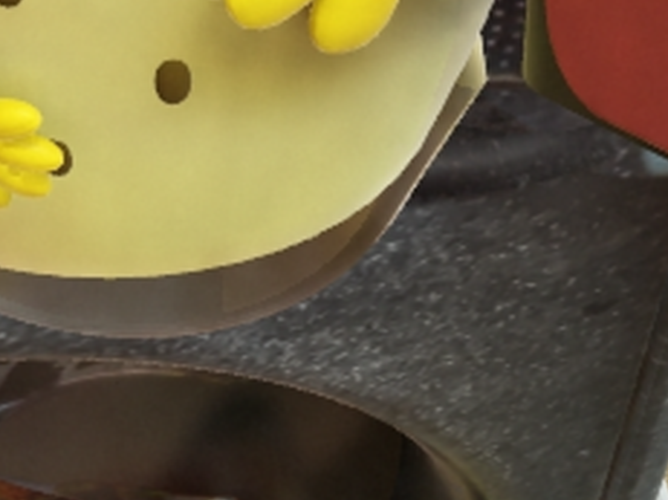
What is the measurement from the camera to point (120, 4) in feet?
0.466

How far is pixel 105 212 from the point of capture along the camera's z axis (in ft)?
0.562

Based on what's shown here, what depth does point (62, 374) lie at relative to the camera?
0.711 m

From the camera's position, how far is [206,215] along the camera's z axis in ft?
0.574

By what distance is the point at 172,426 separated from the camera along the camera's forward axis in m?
0.760

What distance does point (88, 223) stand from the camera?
0.173 metres

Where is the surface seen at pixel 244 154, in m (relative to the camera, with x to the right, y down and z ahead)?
(-0.008, -0.009, 0.166)

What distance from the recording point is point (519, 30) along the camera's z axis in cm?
49.6

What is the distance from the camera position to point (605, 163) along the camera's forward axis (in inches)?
21.70

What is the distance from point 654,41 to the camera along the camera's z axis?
13.8 centimetres
